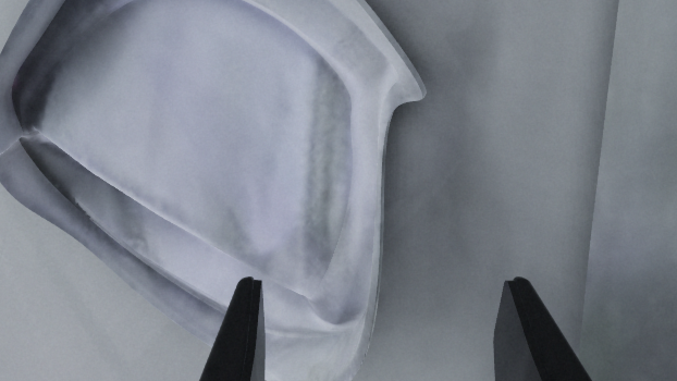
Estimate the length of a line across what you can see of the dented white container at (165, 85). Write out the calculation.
Real size ≈ 6.2 cm
Edge pixels: (29, 0), (384, 221)
Size in the image = √((384 − 29)² + (221 − 0)²) = 418 px
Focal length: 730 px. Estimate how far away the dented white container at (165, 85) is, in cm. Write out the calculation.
Distance from the camera = focal length × real size / size in the image = 730 × 6.2 / 418 = 10.8 cm
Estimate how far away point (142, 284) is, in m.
0.16
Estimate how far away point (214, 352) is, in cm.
8.5
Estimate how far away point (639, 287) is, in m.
0.11
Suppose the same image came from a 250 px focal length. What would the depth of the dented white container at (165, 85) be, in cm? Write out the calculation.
Distance from the camera = focal length × real size / size in the image = 250 × 6.2 / 418 = 3.7 cm
